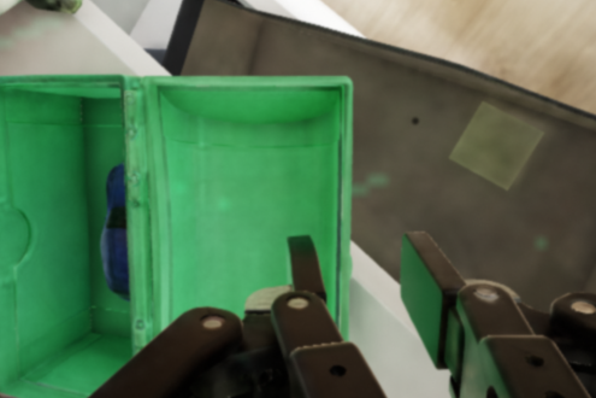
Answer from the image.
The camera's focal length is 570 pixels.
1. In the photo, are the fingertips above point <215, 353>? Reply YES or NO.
YES.
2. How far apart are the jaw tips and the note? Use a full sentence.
From the end effector fingertips to the note it is 27 cm.
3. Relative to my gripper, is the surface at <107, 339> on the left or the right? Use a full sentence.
Compared with the jaws, the surface at <107, 339> is off to the left.
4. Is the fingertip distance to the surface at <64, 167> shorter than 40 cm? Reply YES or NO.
YES.
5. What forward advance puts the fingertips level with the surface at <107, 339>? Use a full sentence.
Looking down the gripper's axis, the fingertips are behind the surface at <107, 339> by 10 cm.
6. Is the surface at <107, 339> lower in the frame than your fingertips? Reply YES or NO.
YES.
